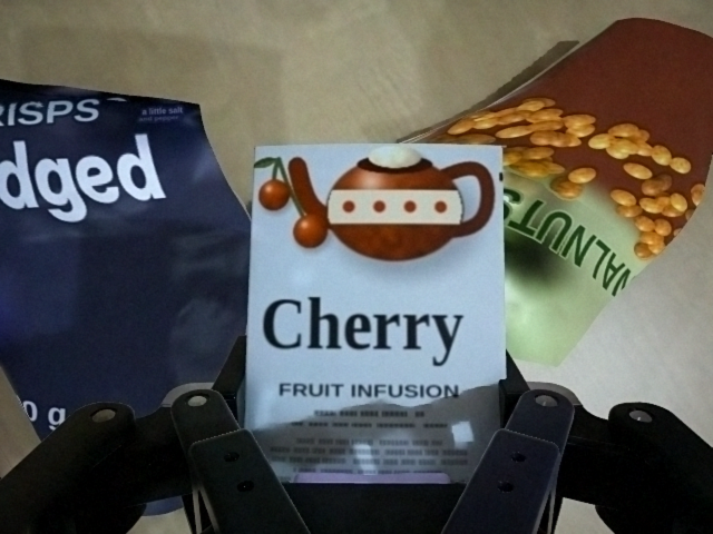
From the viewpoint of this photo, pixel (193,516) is 12.0 centimetres away.
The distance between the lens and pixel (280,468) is 13.6 centimetres.
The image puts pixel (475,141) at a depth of 35.6 centimetres.
